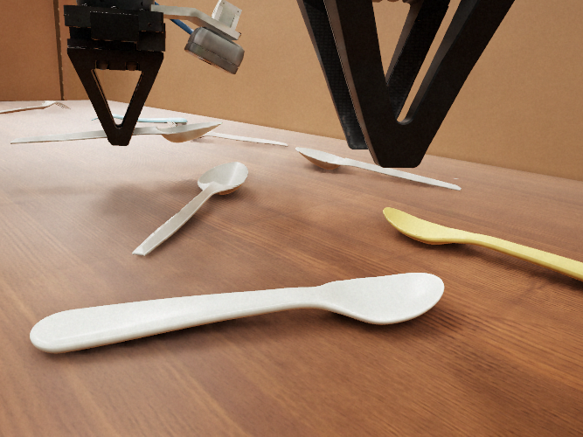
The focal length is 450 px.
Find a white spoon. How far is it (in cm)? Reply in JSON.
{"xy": [421, 296], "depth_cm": 18.7}
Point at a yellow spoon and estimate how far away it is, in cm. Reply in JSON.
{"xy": [559, 265], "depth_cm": 22.0}
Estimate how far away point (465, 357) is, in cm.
16.1
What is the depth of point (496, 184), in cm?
42.9
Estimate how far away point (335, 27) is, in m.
0.134
